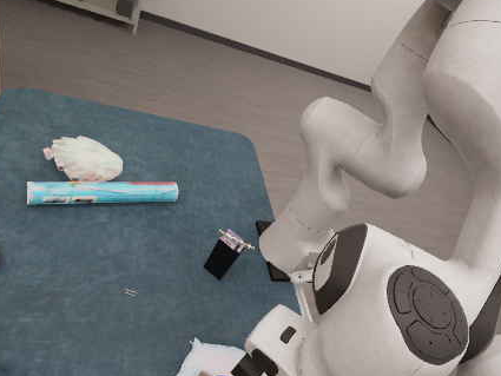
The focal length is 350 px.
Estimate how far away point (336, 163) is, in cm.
66.2
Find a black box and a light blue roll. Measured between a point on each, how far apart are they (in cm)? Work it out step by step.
Black box: pixel (221, 255), depth ≈ 70.3 cm
Light blue roll: pixel (52, 189), depth ≈ 69.6 cm
Gap in the image plane ≈ 36.0 cm
Depth gap = 70.3 - 69.6 = 0.7 cm
Total distance = √(gap in the image plane² + depth gap²) = √(36.0² + 0.7²) = 36.0 cm
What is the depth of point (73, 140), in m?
0.794
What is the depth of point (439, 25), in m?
0.498
